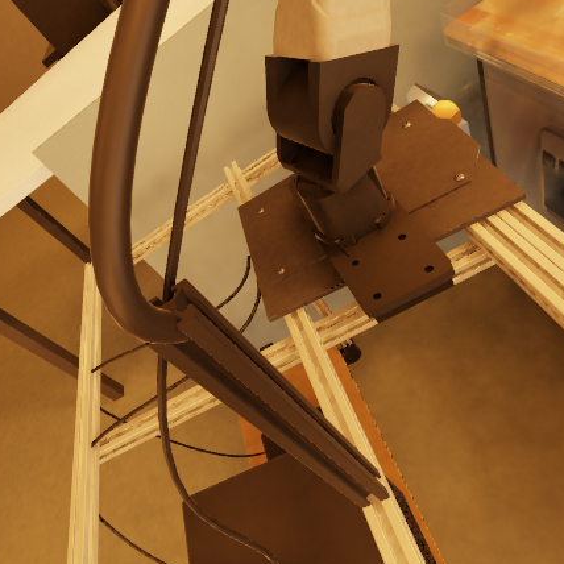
the spot at (309,1) range from camera (cm) ... 27.8
camera-to-spot at (33,536) distance (cm) ... 110.9
camera-to-spot at (140,515) distance (cm) ... 101.8
depth reading for the spot at (148,78) (cm) ... 11.3
closer one (the spot at (190,219), the spot at (388,199)) ... spot at (388,199)
